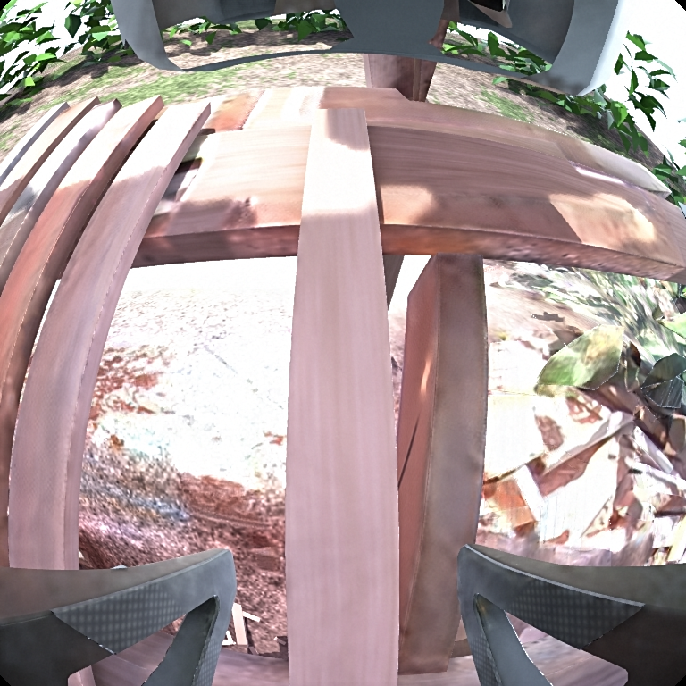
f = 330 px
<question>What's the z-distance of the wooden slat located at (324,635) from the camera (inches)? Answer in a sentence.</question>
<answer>The wooden slat located at (324,635) lies at roughly 3.0 inches from the camera.</answer>
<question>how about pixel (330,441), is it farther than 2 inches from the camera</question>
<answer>yes</answer>
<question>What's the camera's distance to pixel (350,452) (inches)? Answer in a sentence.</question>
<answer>Relative to the camera, pixel (350,452) sits at a depth of 4.0 inches.</answer>
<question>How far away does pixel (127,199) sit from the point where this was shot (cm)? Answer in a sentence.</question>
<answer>Relative to the camera, pixel (127,199) sits at a depth of 14.4 centimetres.</answer>
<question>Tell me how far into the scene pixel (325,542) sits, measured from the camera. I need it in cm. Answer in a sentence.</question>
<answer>Pixel (325,542) is at a depth of 9.0 centimetres.</answer>
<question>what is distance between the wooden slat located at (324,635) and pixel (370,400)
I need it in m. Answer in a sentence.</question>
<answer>The segment joining the wooden slat located at (324,635) and pixel (370,400) has a length of 0.084 metres.</answer>
